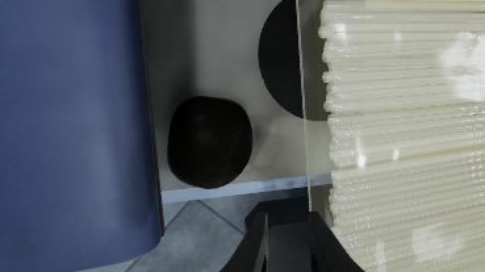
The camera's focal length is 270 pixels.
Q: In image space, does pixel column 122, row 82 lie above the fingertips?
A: Yes.
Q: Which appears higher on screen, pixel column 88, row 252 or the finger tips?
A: The finger tips.
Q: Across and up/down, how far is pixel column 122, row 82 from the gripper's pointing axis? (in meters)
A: Left by 0.244m and down by 0.045m.
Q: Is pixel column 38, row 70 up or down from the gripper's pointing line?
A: Down.
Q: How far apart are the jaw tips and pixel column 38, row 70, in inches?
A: 17.6in.
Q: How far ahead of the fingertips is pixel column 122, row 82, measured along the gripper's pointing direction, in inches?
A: 12.9in.
